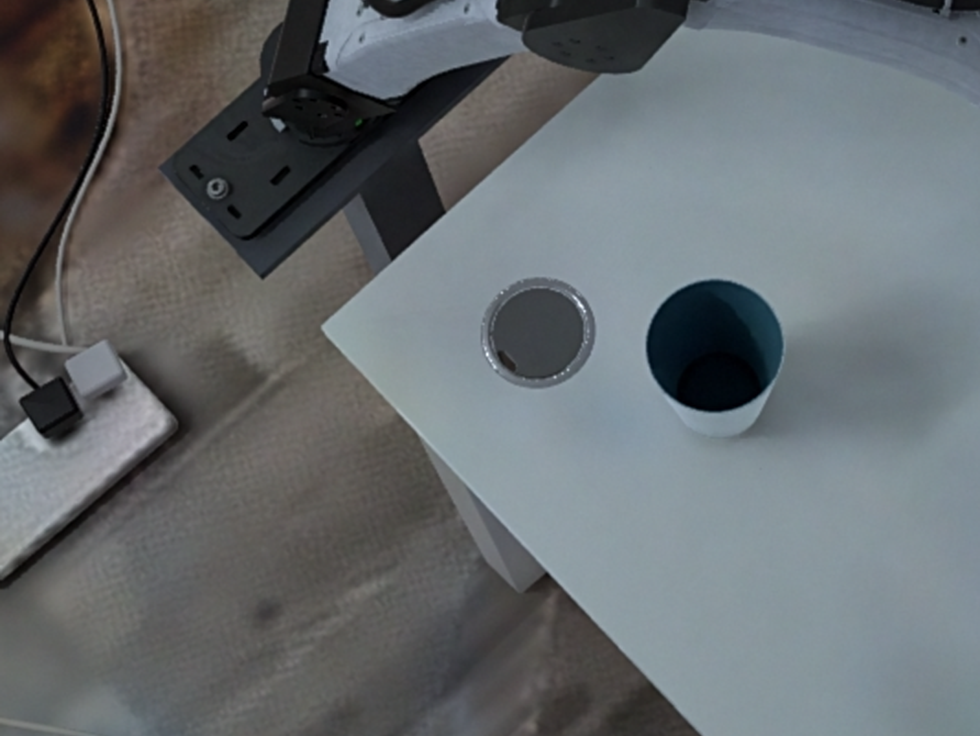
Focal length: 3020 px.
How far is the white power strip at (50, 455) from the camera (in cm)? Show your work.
Physical size ≈ 9.1 cm
Edge pixels: (22, 422), (91, 503)
Size in pixels = √((91 - 22)² + (503 - 422)²) = 106 px
Distance = focal length × physical size / size in pixels = 3020 × 9.1 / 106 = 259.3 cm
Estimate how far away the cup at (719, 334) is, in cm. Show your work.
Physical size ≈ 8.4 cm
Edge pixels: (679, 416), (745, 284)
Size in pixels = √((745 - 679)² + (416 - 284)²) = 148 px
Distance = focal length × physical size / size in pixels = 3020 × 8.4 / 148 = 171.4 cm
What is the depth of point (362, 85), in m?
1.687
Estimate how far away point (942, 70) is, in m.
1.477
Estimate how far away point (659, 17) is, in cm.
143.3
